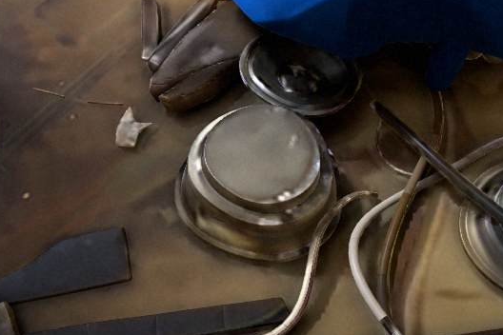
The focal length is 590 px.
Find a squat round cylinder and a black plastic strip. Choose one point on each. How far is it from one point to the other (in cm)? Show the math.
Squat round cylinder: at (251, 194), depth ≈ 22.9 cm
Black plastic strip: at (53, 273), depth ≈ 24.6 cm
Difference in the image plane ≈ 8.9 cm
Depth difference = 24.6 - 22.9 = 1.7 cm
Distance = √(difference in the image plane² + depth difference²) = √(8.9² + 1.7²) = 9.1 cm
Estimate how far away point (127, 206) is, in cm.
26.3
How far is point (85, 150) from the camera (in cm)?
27.6
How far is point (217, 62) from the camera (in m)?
0.284
